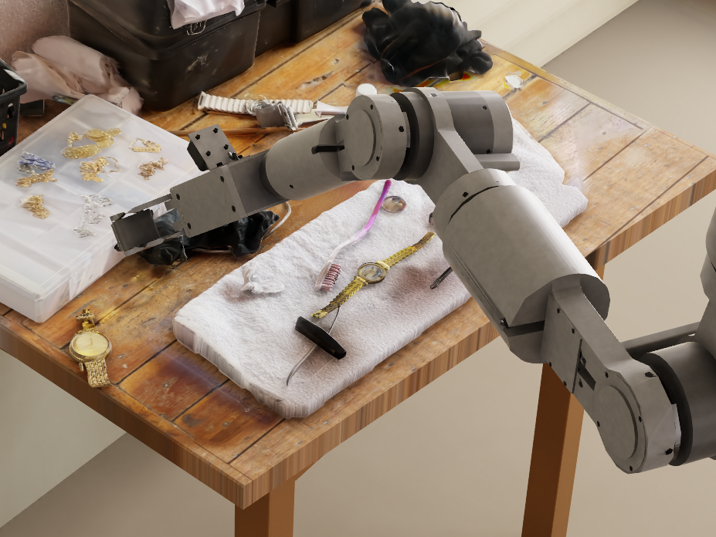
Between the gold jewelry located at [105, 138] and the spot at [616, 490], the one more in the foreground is the gold jewelry located at [105, 138].
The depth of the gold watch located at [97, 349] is 7.9 feet.
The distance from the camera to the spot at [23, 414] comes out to 10.2 feet.
